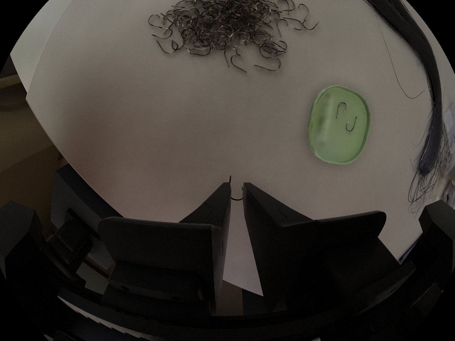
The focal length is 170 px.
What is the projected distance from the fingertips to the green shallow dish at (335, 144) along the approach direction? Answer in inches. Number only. 1.1
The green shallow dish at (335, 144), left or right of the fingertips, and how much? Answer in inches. 3.5 right
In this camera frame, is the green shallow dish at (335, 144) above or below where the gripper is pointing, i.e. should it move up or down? up
